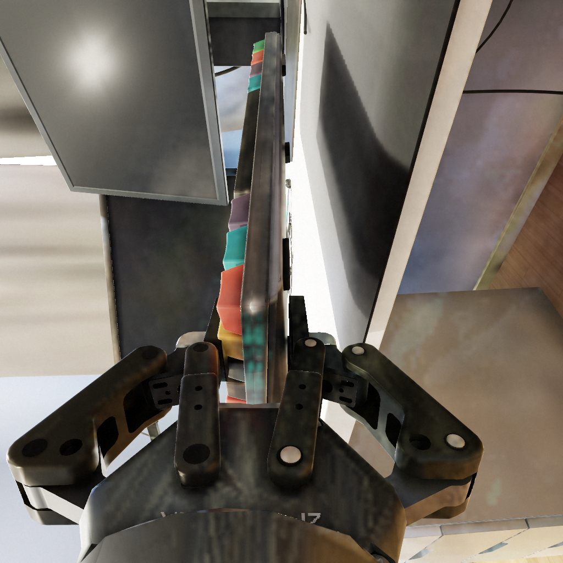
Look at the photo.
what is distance of the black mechanical keyboard at (252, 321) to the camera
Tell me briefly.

15 cm from the camera.

Okay, the surface at (493, 330) versus the surface at (110, 397): which one's closer to the camera? Tell me briefly.

Should be the surface at (110, 397).

Between the surface at (432, 512) and the surface at (558, 142), which is nearer the lens? Tell me briefly.

Should be the surface at (432, 512).

Q: distance between the black mechanical keyboard at (252, 321) and the surface at (110, 397)? Tell me briefly.

5 cm

Is the separation between the surface at (159, 252) and the camera under 200 cm?

Yes.

Find the depth of the surface at (459, 31). Tell me briefly.

The surface at (459, 31) sits about 17 cm away.

